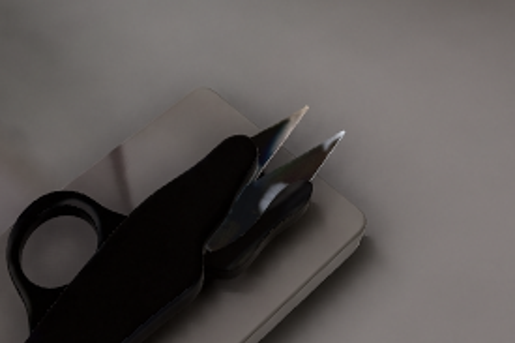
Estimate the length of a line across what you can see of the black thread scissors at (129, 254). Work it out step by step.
True size ~ 4.3 cm
Edge pixels: (82, 193), (175, 313)
Apparent size = sqrt((175 - 82)**2 + (313 - 193)**2) = 152 px
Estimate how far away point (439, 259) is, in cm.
21.4
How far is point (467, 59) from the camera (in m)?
0.251
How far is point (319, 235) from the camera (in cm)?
20.3
